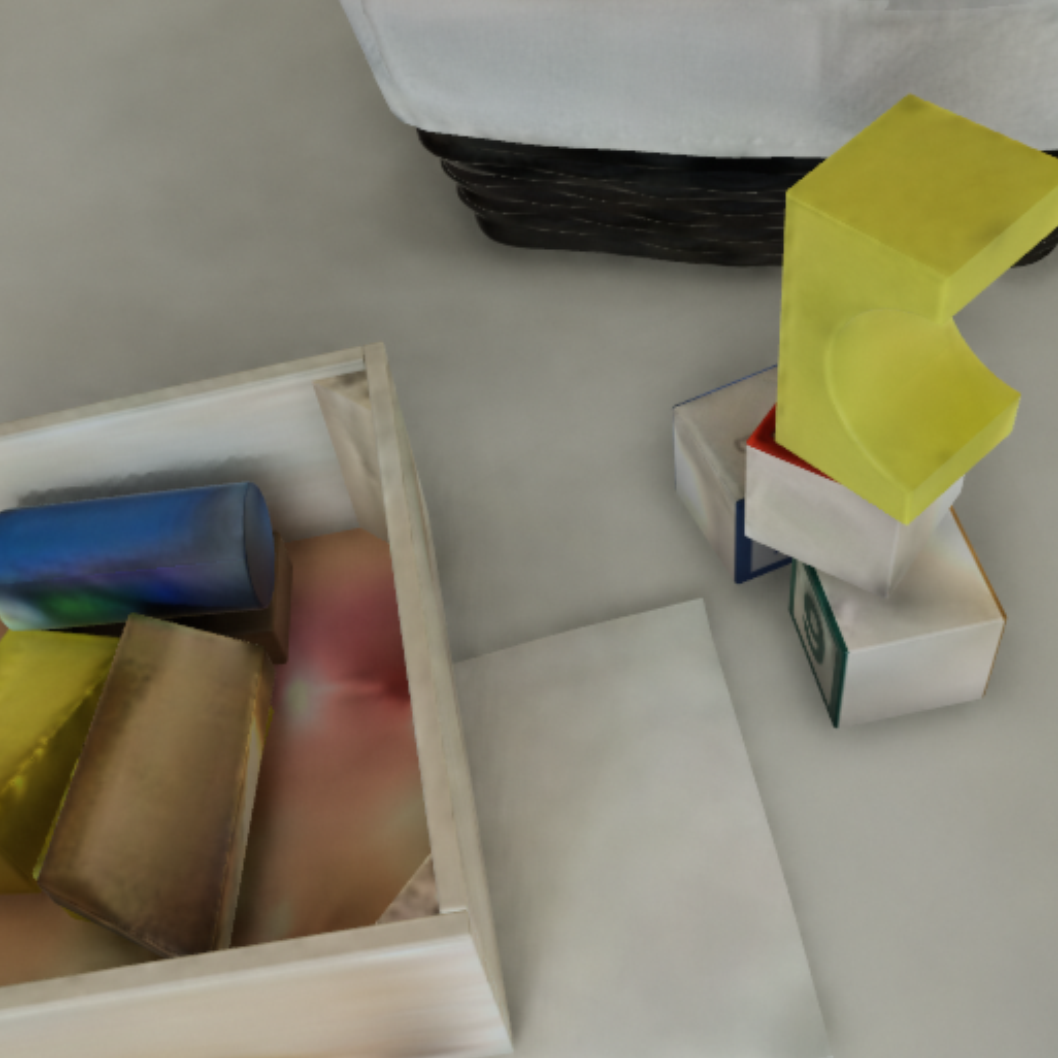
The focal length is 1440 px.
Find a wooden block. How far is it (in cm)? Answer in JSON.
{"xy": [161, 764], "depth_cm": 28.4}
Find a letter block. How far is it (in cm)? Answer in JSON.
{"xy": [856, 646], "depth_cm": 27.4}
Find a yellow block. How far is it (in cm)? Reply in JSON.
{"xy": [883, 347], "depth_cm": 24.5}
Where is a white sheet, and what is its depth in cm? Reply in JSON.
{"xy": [696, 906], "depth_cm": 28.1}
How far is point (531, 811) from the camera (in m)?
0.300
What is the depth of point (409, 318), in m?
0.394
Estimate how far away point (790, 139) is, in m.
0.326
